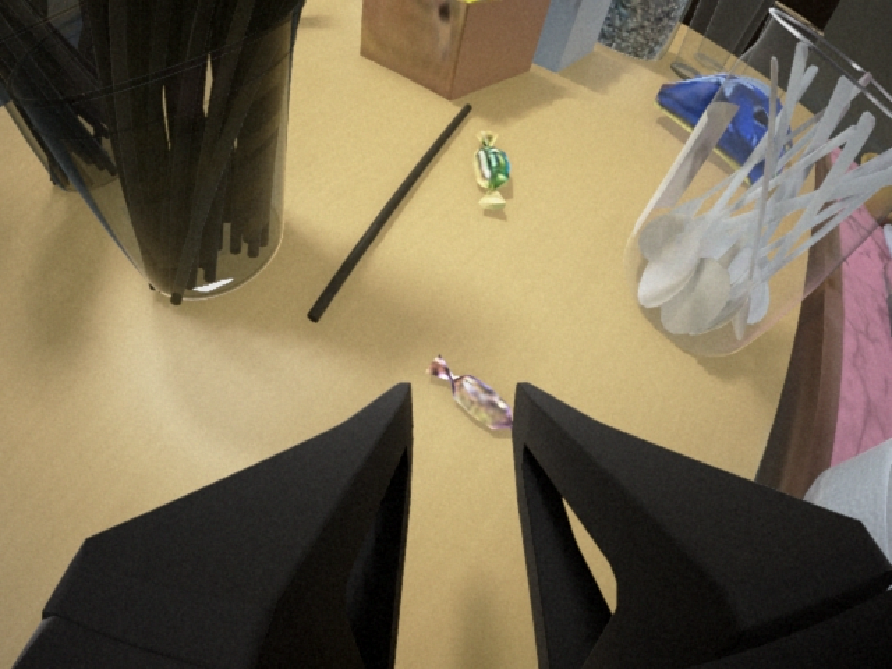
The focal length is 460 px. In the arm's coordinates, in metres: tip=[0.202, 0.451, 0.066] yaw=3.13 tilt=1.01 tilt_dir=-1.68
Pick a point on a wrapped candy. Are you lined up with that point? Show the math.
Wrapped candy: pixel (487, 399)
Going straight down, the gripper lands at: (423, 481)
Error right in the image ≈ 0.023 m
Error up in the image ≈ 0.031 m
Image right, in the arm's axes = (cos(yaw), sin(yaw)) = (cos(3.13), sin(3.13)) = (-1.000, 0.012)
Image up, in the arm's axes = (-sin(yaw), cos(yaw)) = (-0.012, -1.000)
Move = error right × image right + error up × image up = 0.023 × (-1.000, 0.012) + 0.031 × (-0.012, -1.000) = (-0.023, -0.031) m
New position = tip + move = (0.202, 0.451) + (-0.023, -0.031) = (0.179, 0.420) m
Distance to move = √((-0.023)² + (-0.031)²) = 0.039 m
Lined up (within 0.02 m)? 0.039 ≥ 0.02, so no
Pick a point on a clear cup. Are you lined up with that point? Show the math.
Clear cup: pixel (152, 167)
Going straight down, the gripper lands at: (423, 481)
Error right in the image ≈ -0.095 m
Error up in the image ≈ 0.062 m
Image right, in the arm's axes = (cos(yaw), sin(yaw)) = (cos(3.13), sin(3.13)) = (-1.000, 0.012)
Image up, in the arm's axes = (-sin(yaw), cos(yaw)) = (-0.012, -1.000)
Move = error right × image right + error up × image up = -0.095 × (-1.000, 0.012) + 0.062 × (-0.012, -1.000) = (0.094, -0.063) m
New position = tip + move = (0.202, 0.451) + (0.094, -0.063) = (0.296, 0.388) m
Distance to move = √(0.094² + (-0.063)²) = 0.113 m
Lined up (within 0.02 m)? 0.113 ≥ 0.02, so no
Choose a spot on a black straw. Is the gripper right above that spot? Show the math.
Black straw: pixel (375, 230)
Going straight down, the gripper lands at: (423, 481)
Error right in the image ≈ -0.027 m
Error up in the image ≈ 0.117 m
Image right, in the arm's axes = (cos(yaw), sin(yaw)) = (cos(3.13), sin(3.13)) = (-1.000, 0.012)
Image up, in the arm's axes = (-sin(yaw), cos(yaw)) = (-0.012, -1.000)
Move = error right × image right + error up × image up = -0.027 × (-1.000, 0.012) + 0.117 × (-0.012, -1.000) = (0.026, -0.117) m
New position = tip + move = (0.202, 0.451) + (0.026, -0.117) = (0.228, 0.334) m
Distance to move = √(0.026² + (-0.117)²) = 0.120 m
Lined up (within 0.02 m)? 0.120 ≥ 0.02, so no
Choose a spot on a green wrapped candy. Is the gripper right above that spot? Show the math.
Green wrapped candy: pixel (485, 163)
Going straight down, the gripper lands at: (423, 481)
Error right in the image ≈ 0.029 m
Error up in the image ≈ 0.173 m
Image right, in the arm's axes = (cos(yaw), sin(yaw)) = (cos(3.13), sin(3.13)) = (-1.000, 0.012)
Image up, in the arm's axes = (-sin(yaw), cos(yaw)) = (-0.012, -1.000)
Move = error right × image right + error up × image up = 0.029 × (-1.000, 0.012) + 0.173 × (-0.012, -1.000) = (-0.031, -0.173) m
New position = tip + move = (0.202, 0.451) + (-0.031, -0.173) = (0.171, 0.278) m
Distance to move = √((-0.031)² + (-0.173)²) = 0.176 m
Lined up (within 0.02 m)? 0.176 ≥ 0.02, so no
